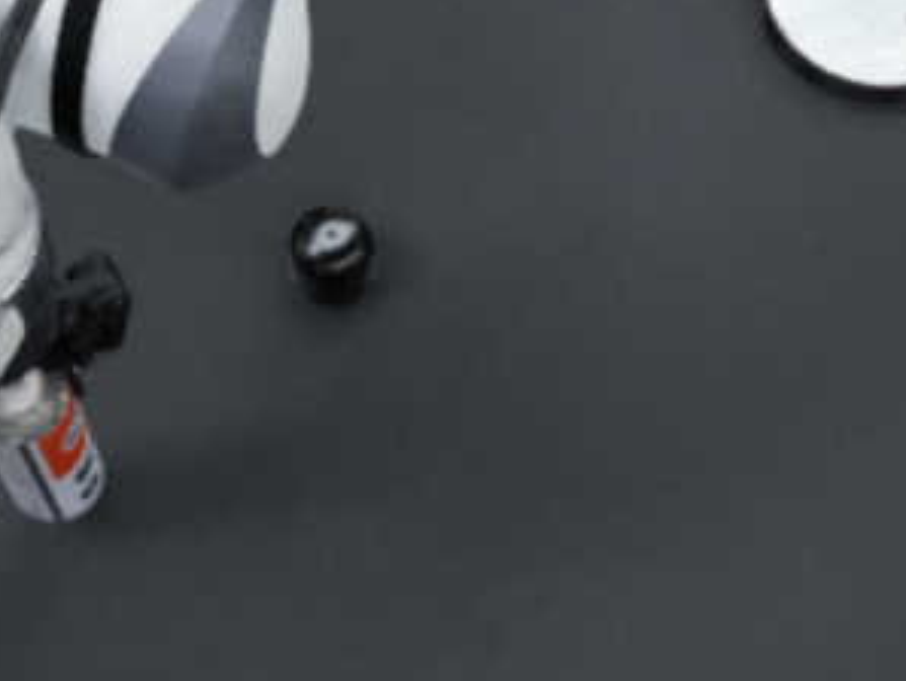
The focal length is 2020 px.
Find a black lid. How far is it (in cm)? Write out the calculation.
Pixel: (332, 256)
Endpoints: (331, 204), (331, 307)
Span in pixels = 307 - 204 = 103 px
Real span: about 6.4 cm
Depth = focal length * real span / span in pixels = 2020 * 6.4 / 103 = 125.5 cm
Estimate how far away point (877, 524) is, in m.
1.25
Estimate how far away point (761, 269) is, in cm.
130.6
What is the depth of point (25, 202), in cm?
83.4
